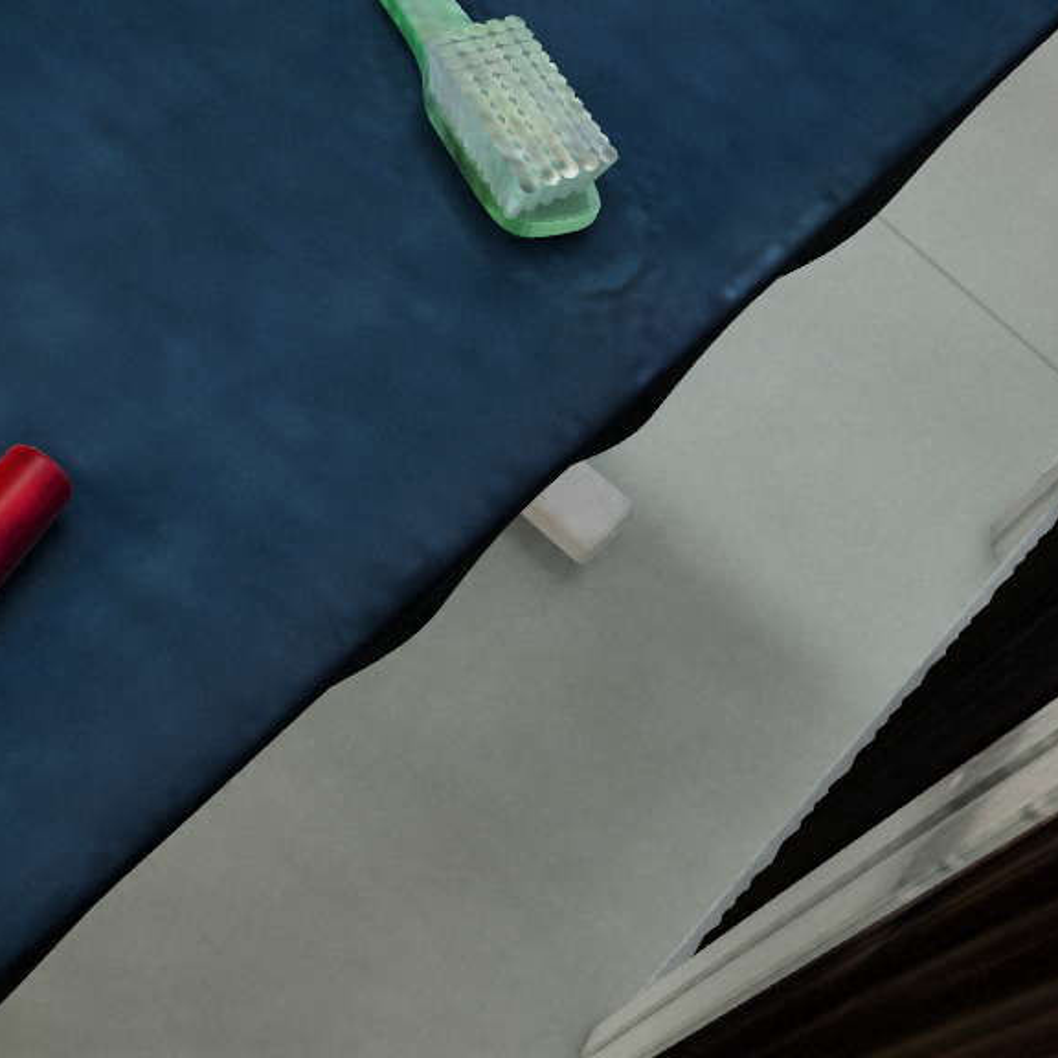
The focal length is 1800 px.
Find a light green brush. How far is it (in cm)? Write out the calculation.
Position in the image: (511, 164)
Endpoints: (442, 142), (554, 64)
Apparent size = √((554 - 442)² + (142 - 64)²) = 136 px
Physical size ≈ 3.8 cm
Distance from the camera = focal length × physical size / apparent size = 1800 × 3.8 / 136 = 50.3 cm
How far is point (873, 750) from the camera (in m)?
1.126
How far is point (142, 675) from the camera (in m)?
0.428
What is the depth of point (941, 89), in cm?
55.1
